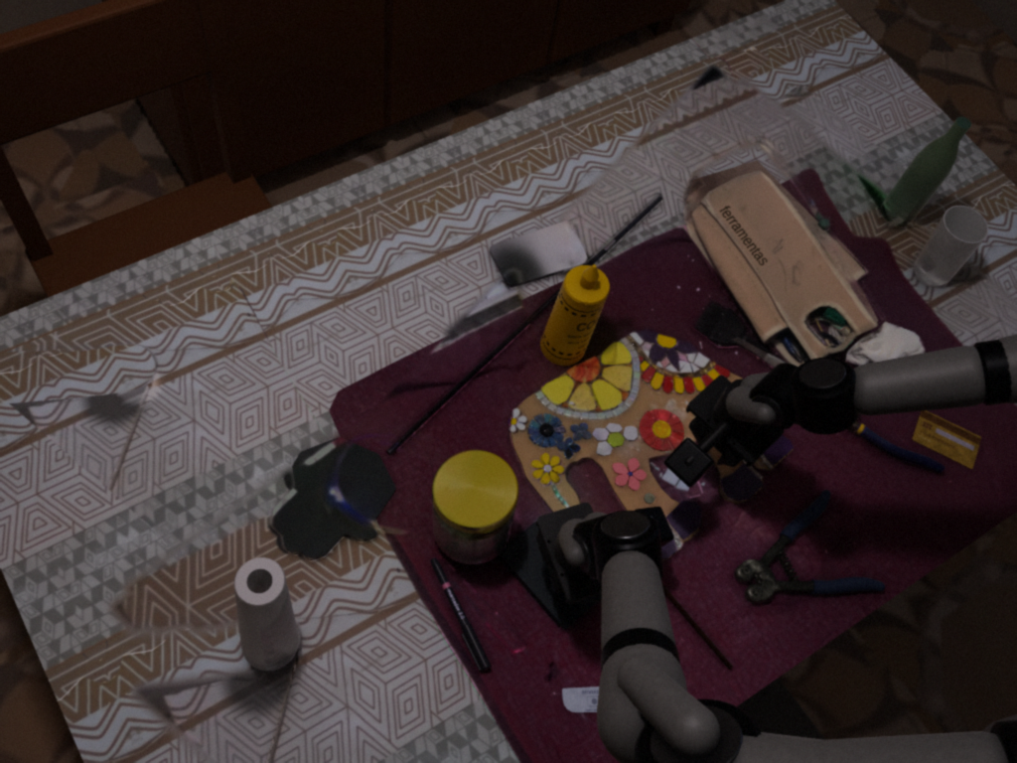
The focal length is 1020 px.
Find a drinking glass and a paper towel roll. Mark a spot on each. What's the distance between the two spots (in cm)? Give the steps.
Drinking glass: pixel (953, 242), depth ≈ 141.7 cm
Paper towel roll: pixel (260, 632), depth ≈ 104.7 cm
Offset in the image plane ≈ 98.5 cm
Depth offset = 141.7 - 104.7 = 37.0 cm
Total distance = √(offset in the image plane² + depth offset²) = √(98.5² + 37.0²) = 105.2 cm
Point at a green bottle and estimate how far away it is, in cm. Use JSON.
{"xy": [929, 173], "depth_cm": 143.8}
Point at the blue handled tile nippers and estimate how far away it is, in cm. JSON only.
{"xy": [768, 579], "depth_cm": 124.4}
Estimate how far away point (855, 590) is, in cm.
125.5
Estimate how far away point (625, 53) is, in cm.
275.9
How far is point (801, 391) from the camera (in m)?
1.033
